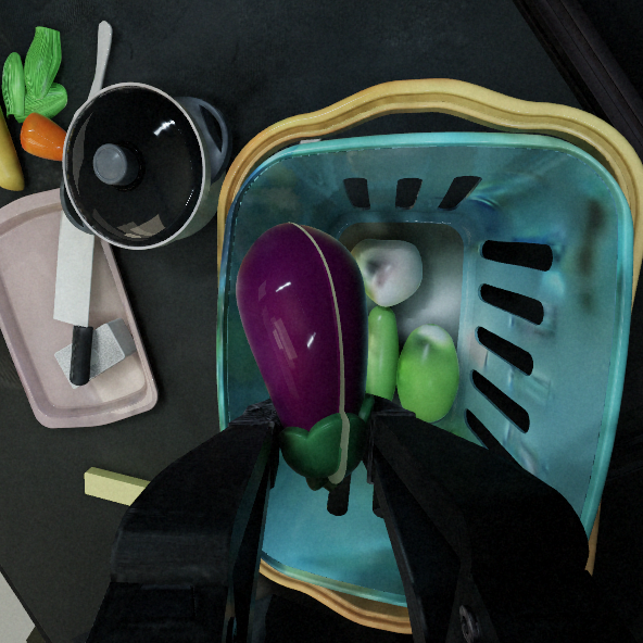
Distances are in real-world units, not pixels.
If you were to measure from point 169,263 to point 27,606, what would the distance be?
1.543 ft

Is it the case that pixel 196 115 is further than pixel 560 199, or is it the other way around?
pixel 196 115

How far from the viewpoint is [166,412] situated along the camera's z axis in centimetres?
38.7

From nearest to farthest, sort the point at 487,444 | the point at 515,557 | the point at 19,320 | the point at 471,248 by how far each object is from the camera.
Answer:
1. the point at 515,557
2. the point at 471,248
3. the point at 487,444
4. the point at 19,320

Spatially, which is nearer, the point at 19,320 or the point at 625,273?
the point at 625,273

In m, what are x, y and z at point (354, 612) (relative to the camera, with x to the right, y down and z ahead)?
(0.017, 0.164, 0.248)

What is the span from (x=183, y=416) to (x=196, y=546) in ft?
1.118

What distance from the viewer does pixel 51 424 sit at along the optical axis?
0.399m

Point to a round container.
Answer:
[217,163]

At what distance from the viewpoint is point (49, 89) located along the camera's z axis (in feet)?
1.038

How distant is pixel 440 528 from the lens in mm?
81

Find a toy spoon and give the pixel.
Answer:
(103, 49)

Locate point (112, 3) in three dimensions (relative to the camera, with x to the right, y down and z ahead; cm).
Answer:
(-17.1, -26.1, 29.7)

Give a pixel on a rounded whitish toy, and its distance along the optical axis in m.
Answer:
(383,282), 0.274 m

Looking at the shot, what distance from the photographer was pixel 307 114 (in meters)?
0.183

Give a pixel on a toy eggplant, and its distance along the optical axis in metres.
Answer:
(324, 427), 0.112 metres

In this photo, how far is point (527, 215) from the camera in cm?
23.1

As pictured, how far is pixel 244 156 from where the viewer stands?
0.635 feet

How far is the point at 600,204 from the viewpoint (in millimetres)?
178

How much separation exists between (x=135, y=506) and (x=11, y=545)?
0.564 metres

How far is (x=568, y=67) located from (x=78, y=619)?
703mm
